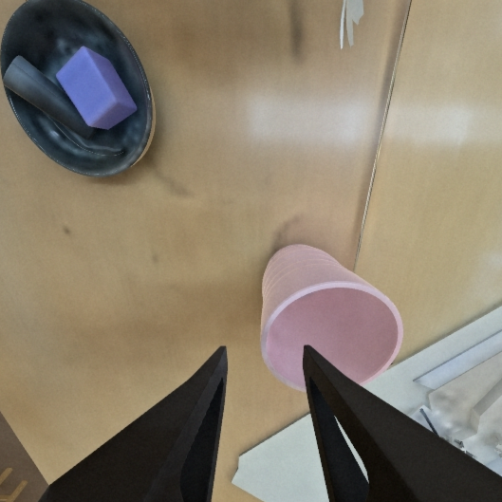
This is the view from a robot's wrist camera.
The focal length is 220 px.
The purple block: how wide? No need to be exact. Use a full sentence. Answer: Side to side, the width of the purple block is about 3 centimetres.
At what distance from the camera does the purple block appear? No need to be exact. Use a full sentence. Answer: The purple block lies at roughly 13 centimetres from the camera.
